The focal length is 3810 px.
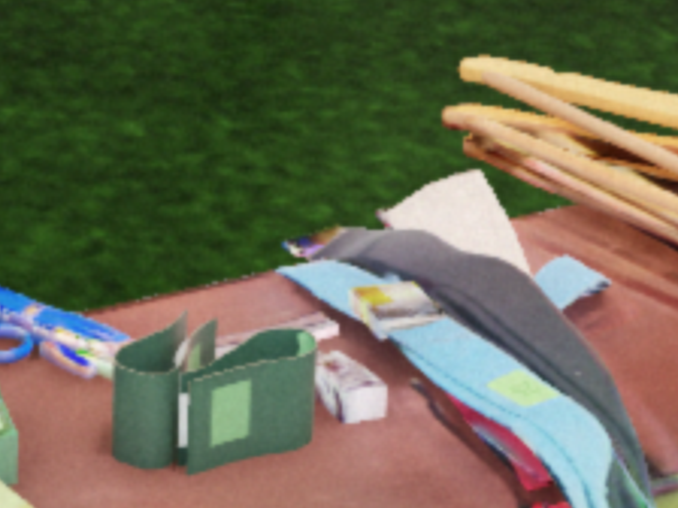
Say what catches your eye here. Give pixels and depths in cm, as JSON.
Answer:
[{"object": "dark grey fabric belt", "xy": [434, 264], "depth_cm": 212.0}, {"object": "blue fabric belt", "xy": [597, 497], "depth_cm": 191.3}]

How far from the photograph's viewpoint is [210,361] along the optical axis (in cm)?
200.9

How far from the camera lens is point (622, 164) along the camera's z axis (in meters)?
2.262

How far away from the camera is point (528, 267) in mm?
2149

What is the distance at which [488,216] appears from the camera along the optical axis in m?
2.199

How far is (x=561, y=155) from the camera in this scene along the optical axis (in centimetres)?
222.8

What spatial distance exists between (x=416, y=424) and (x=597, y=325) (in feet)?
0.521

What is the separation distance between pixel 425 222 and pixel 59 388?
0.269m

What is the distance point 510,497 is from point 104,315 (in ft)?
0.924

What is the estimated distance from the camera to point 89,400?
2.031 metres

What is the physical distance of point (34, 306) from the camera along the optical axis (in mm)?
2086

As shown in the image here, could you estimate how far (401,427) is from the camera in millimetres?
2021

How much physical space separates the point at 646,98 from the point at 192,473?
446 mm

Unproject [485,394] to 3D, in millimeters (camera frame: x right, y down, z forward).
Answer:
(77, 73, 1988)

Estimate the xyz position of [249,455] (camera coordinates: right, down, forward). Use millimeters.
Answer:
(-46, 105, 1983)
